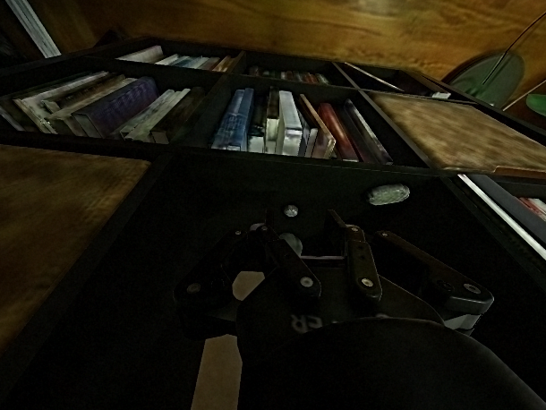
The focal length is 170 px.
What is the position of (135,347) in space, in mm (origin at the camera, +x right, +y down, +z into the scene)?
(-129, 133, 161)

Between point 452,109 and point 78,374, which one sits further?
point 452,109

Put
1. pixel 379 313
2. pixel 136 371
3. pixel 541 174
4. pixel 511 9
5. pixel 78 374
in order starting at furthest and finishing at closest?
1. pixel 511 9
2. pixel 541 174
3. pixel 136 371
4. pixel 78 374
5. pixel 379 313

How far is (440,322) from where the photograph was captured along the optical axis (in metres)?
0.065

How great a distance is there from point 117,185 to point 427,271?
0.260 m

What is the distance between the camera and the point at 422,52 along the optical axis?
0.684 m

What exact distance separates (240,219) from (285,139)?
0.585 ft

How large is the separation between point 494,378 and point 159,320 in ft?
0.855

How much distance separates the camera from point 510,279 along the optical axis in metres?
0.153

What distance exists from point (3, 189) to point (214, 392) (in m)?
0.466

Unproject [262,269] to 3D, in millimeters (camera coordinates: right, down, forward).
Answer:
(-7, 43, 117)

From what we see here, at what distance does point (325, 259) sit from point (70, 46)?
122.9 centimetres

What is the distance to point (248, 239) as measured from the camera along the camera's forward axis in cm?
11.9

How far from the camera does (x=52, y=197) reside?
15.9 cm

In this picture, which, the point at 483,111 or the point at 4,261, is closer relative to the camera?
the point at 4,261

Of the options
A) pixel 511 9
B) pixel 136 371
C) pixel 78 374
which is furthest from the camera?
pixel 511 9

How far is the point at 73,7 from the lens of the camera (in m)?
0.613

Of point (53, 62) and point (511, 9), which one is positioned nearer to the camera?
point (53, 62)

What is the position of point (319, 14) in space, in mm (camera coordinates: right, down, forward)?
(165, -683, 613)

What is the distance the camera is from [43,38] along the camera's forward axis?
0.672 metres

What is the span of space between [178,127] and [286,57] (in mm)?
595

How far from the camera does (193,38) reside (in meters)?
0.668

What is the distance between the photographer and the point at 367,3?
591mm
